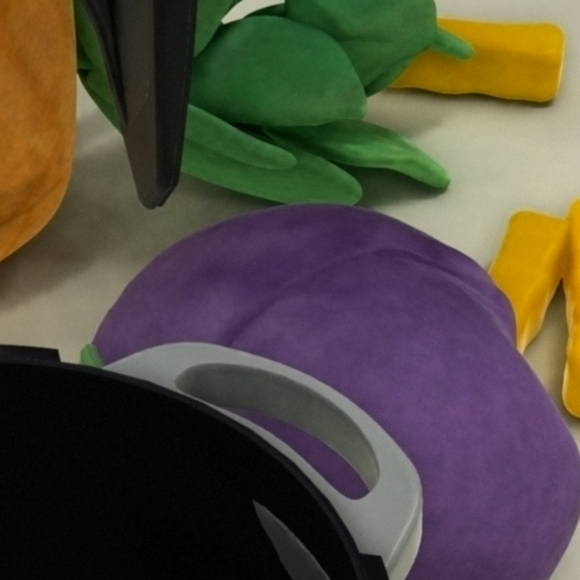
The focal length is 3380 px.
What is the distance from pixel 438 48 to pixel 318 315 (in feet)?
0.467

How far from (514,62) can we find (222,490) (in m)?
0.224

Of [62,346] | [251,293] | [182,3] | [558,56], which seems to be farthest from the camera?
[558,56]

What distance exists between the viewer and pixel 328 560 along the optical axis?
0.431 m

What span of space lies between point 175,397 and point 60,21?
0.155m

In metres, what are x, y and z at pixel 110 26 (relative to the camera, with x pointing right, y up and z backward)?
(-0.026, 0.039, -0.497)

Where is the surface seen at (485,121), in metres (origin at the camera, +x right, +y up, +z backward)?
(0.038, 0.033, -0.656)

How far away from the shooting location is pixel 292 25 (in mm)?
611

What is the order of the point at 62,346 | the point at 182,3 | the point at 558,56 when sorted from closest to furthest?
the point at 182,3, the point at 62,346, the point at 558,56

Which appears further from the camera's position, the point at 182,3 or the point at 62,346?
the point at 62,346

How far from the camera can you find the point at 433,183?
63.4 cm

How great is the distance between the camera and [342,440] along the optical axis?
453 millimetres

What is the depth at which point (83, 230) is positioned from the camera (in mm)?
625

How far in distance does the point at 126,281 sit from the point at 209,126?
1.32 inches

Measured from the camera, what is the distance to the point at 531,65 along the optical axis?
65.5 centimetres

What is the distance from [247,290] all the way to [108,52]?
45 mm

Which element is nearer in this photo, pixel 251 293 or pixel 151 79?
pixel 151 79

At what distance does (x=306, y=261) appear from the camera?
1.707 ft

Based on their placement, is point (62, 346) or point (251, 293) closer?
point (251, 293)

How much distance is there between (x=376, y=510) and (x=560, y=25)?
0.262 m

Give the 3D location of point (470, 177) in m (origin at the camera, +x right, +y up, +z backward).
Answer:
(0.034, 0.021, -0.642)

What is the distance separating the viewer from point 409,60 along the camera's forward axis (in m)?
0.621

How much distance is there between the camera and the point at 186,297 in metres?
0.521
